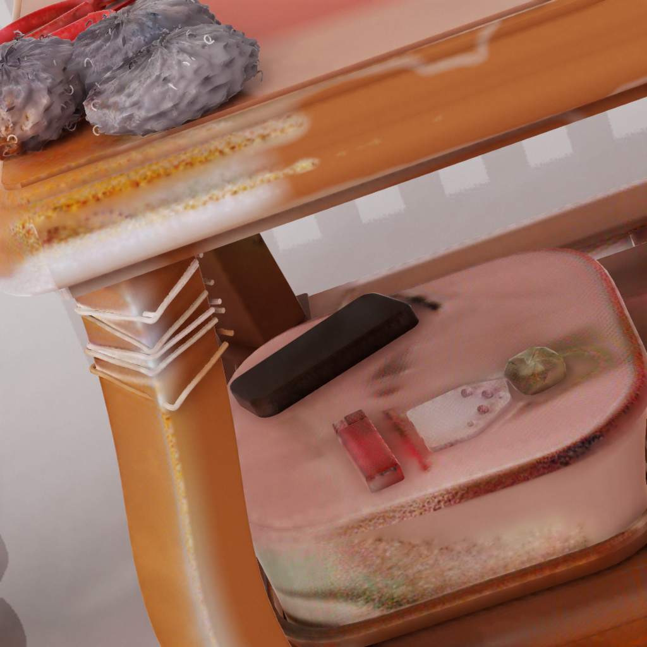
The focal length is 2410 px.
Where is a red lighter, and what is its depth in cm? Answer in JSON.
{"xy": [363, 443], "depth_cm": 137.4}
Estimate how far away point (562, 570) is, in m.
1.356
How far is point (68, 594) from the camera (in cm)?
167.1
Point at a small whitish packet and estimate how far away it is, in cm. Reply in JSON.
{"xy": [443, 418], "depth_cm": 138.3}
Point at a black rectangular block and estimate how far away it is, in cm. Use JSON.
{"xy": [285, 373], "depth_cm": 147.4}
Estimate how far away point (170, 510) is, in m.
1.202
